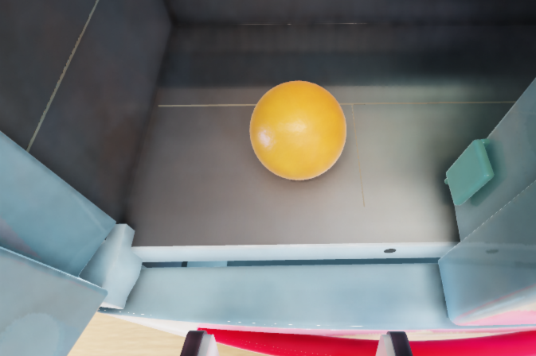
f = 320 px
Question: At what distance from the camera does the rounded orange toy at (303, 114) appear in millimeters?
Answer: 141 millimeters

Question: Check whether the rounded orange toy at (303, 114) measures more than 100 millimeters from side to side. Yes or no?
Answer: No

